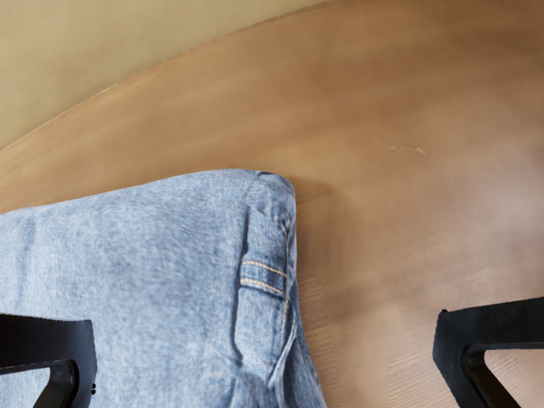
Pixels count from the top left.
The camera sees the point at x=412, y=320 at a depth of 176 mm.
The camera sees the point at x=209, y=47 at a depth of 281 mm.
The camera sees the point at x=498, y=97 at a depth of 223 mm.
